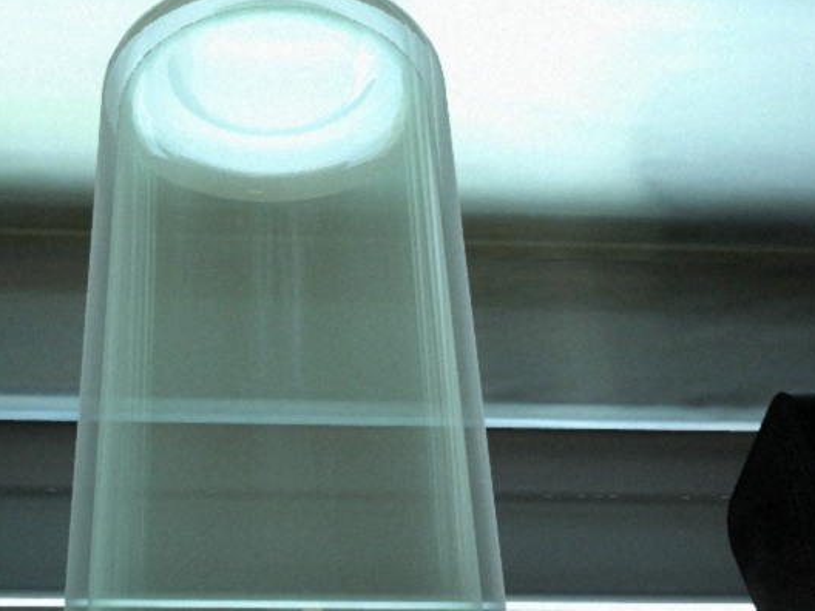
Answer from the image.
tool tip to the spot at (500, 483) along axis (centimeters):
3
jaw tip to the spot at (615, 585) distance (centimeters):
8
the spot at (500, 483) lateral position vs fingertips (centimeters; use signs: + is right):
+3
